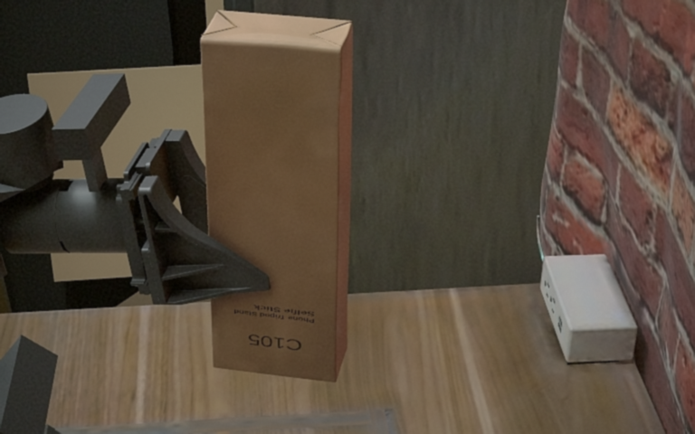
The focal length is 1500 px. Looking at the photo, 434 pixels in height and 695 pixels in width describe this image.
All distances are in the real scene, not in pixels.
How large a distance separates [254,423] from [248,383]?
0.065m

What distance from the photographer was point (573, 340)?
1551 millimetres

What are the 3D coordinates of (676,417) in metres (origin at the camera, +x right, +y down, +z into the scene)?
(0.319, 0.194, 1.458)

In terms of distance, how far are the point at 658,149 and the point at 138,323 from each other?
0.585m

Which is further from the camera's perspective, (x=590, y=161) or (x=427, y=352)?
(x=590, y=161)

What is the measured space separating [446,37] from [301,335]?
5.701 ft

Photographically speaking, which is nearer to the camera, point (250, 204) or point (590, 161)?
point (250, 204)

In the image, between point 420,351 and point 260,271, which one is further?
point 420,351

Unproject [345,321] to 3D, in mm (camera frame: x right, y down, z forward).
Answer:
(-2, 81, 1169)

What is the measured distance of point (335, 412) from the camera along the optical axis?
4.940 ft

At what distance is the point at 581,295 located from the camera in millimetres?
1596

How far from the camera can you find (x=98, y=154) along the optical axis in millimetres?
1120

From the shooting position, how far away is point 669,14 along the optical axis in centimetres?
142.3

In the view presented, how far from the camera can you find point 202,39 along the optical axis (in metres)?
1.026

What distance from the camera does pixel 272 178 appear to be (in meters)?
1.071

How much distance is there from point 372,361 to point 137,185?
0.547 metres

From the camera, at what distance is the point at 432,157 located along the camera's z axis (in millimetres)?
2942
